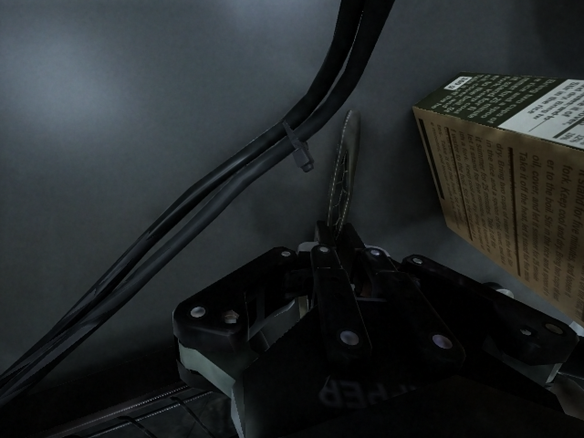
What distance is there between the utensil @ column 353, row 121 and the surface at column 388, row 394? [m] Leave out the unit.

0.118

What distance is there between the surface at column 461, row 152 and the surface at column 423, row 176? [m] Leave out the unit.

0.043

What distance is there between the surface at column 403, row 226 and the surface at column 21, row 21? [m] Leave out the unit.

0.213

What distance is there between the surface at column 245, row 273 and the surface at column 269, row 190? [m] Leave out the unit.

0.060

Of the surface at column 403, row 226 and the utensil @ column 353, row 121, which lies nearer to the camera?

utensil @ column 353, row 121

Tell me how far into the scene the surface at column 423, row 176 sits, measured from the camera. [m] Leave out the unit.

0.172

